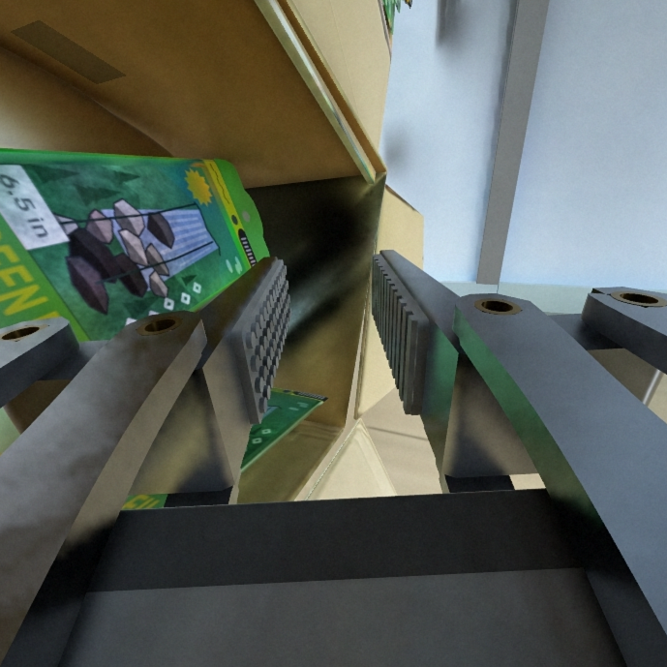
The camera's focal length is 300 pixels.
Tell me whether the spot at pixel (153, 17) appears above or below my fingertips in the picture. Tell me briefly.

In the picture, the spot at pixel (153, 17) is above the fingertips.

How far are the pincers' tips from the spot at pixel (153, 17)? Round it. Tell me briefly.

Around 5 in, I'd say.

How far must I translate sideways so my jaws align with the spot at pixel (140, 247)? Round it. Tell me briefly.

It's 4 in to the left.

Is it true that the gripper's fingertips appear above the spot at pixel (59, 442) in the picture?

Yes.

